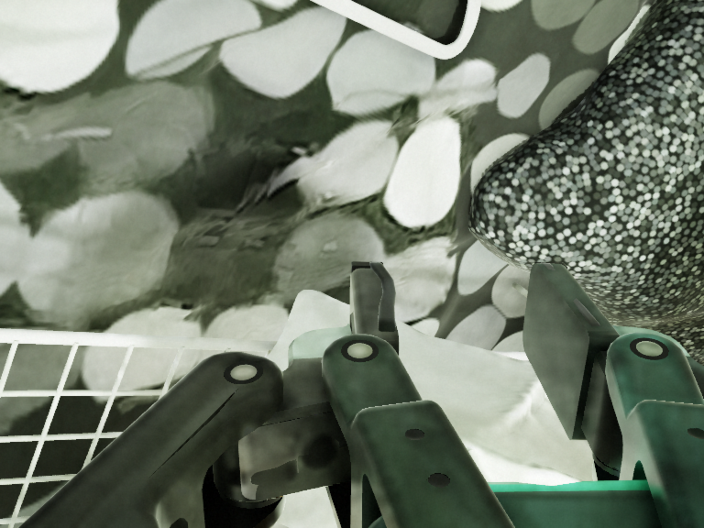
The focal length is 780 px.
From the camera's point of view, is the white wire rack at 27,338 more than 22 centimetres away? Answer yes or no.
Yes
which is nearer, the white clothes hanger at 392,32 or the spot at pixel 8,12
The spot at pixel 8,12
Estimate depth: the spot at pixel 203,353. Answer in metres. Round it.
0.61 metres
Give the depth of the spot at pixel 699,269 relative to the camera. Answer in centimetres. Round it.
68 centimetres
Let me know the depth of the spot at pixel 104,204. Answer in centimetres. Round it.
48 centimetres
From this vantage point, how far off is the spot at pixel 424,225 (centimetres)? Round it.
63 centimetres
